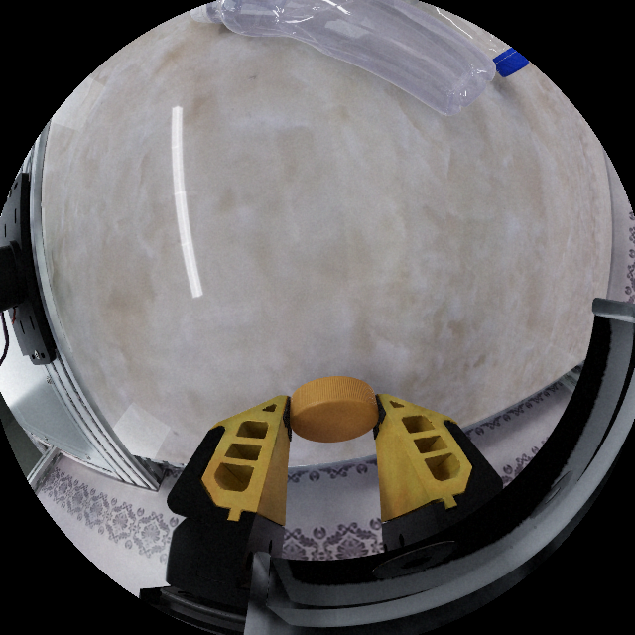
Operator: is the spot at column 273, row 135 closer than 20 cm to the camera
1: No
2: Yes
Robot: 2
Operator: The spot at column 193, row 285 is how far from the camera?
1: 16.3 cm
2: 11.4 cm
Robot: 2
Operator: Does the spot at column 395, row 255 sit beyond the 6 cm mark from the camera?
1: No
2: Yes
Robot: 2
Operator: Can you tell how far the spot at column 441, row 134 is from the camera?
1: 28.5 cm
2: 9.2 cm
3: 16.2 cm
4: 5.3 cm
Robot: 2
Operator: For this image, is the spot at column 400, row 244 less than 5 cm away from the camera?
1: No
2: Yes
Robot: 1
Operator: How much is the distance from the spot at column 395, row 255 to the spot at column 400, row 244?
Robot: 0.7 cm
Operator: Guess how far the spot at column 387, row 440 is from the lens.
1: 8.0 cm
2: 13.2 cm
Robot: 1
Operator: Need depth of the spot at column 522, row 461 from the camera.
1: 167.8 cm
2: 16.9 cm
3: 36.3 cm
4: 78.0 cm
Robot: 2
